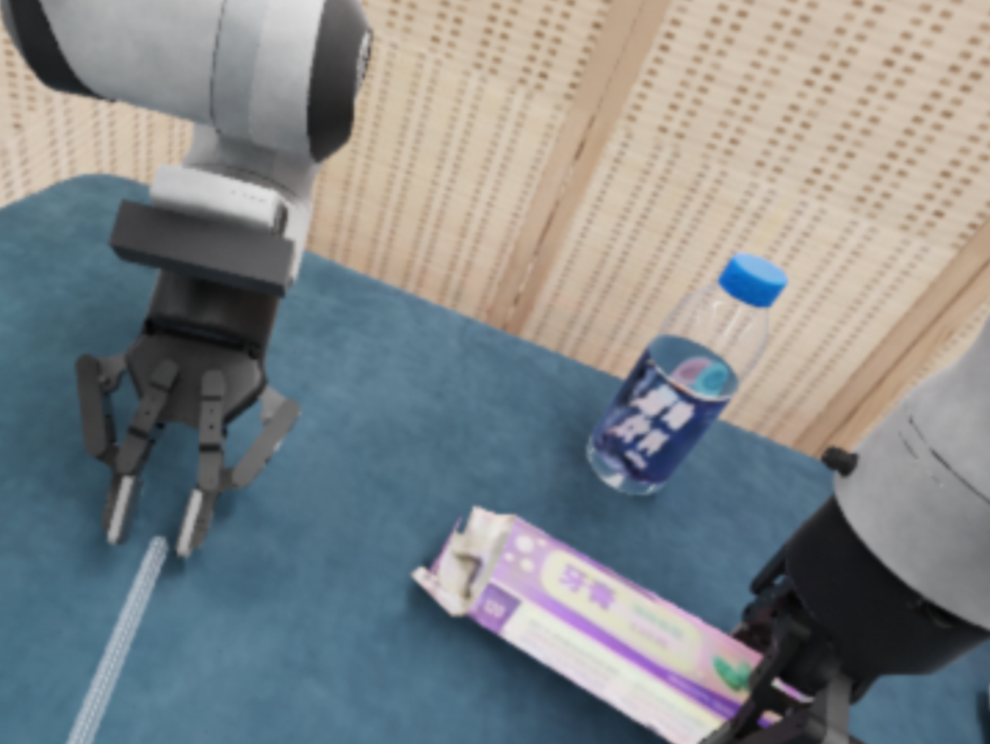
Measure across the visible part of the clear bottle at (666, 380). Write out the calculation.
Real span ≈ 7.0 cm
Edge pixels: (636, 359), (718, 417)
Apparent span = √((718 − 636)² + (417 − 359)²) = 100 px
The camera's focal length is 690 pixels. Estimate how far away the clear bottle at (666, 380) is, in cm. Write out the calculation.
Distance from the camera = focal length × real span / apparent span = 690 × 7.0 / 100 = 48.3 cm
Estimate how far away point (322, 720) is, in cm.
36.6
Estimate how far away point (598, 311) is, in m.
1.041
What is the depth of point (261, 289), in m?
0.370
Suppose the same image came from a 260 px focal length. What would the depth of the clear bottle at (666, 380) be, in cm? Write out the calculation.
Distance from the camera = focal length × real span / apparent span = 260 × 7.0 / 100 = 18.2 cm
